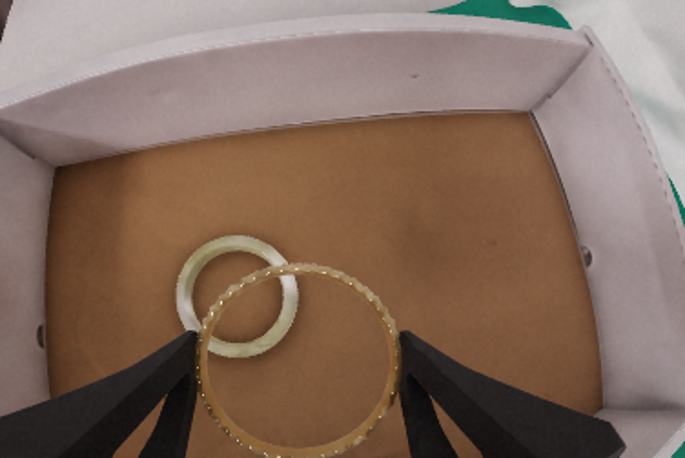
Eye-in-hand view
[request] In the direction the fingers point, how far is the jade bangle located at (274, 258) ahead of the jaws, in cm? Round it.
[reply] 11 cm.
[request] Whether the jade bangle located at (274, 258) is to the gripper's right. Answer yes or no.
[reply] No.
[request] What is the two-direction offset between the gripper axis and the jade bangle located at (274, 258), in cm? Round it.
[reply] Left 2 cm and down 2 cm.
